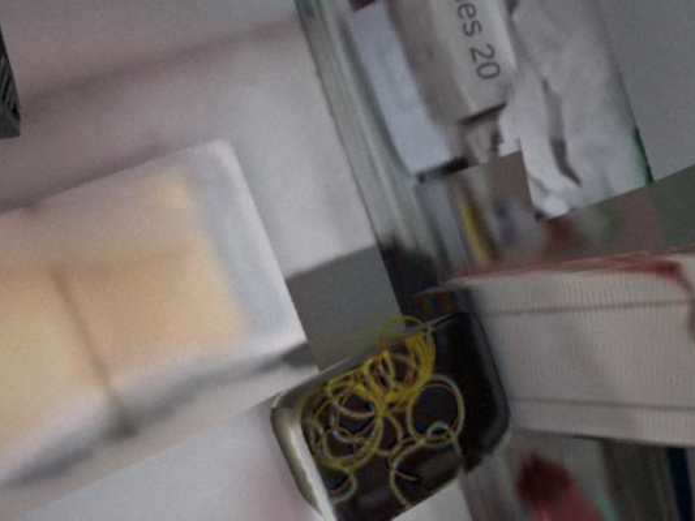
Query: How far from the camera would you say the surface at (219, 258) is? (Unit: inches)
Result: 12.6 inches
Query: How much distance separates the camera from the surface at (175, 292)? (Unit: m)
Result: 0.310 metres
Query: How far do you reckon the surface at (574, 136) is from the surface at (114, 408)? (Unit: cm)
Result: 22.1 centimetres
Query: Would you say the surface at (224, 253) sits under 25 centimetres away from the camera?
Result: no
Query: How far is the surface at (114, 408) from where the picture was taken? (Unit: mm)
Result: 295 millimetres
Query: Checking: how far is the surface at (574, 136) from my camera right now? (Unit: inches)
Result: 15.2 inches
